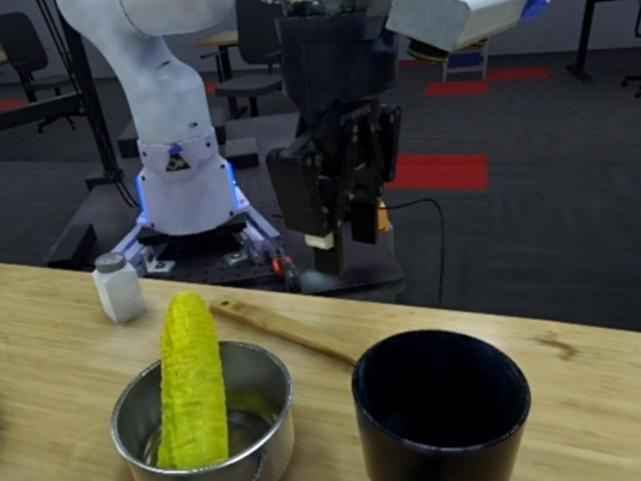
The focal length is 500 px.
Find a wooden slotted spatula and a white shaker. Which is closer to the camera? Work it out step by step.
Wooden slotted spatula: pixel (304, 332), depth: about 46.3 cm
White shaker: pixel (126, 287), depth: about 51.6 cm
Depths: 46.3 < 51.6
Closer to the camera: wooden slotted spatula
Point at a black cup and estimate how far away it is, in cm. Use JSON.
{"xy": [431, 432], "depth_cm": 27.8}
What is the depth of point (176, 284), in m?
0.59
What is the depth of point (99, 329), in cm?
51.9
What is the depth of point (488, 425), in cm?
25.5
